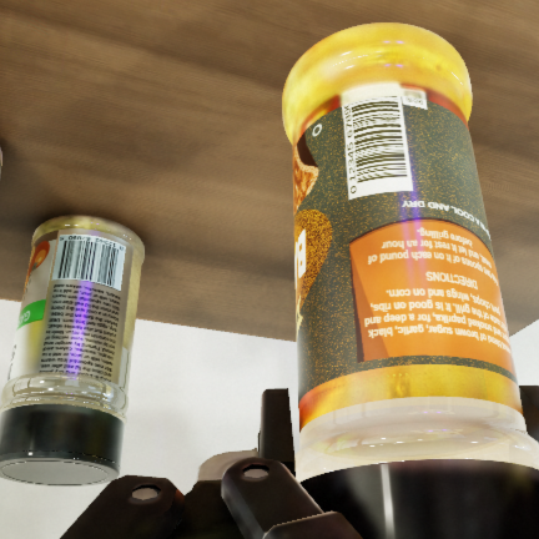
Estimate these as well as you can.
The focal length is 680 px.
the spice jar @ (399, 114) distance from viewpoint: 165mm
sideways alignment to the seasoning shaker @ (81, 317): 117mm left
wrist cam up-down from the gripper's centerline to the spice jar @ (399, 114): 74mm up
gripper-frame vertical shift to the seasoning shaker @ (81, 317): 13mm down
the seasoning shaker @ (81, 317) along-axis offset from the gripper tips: 136mm
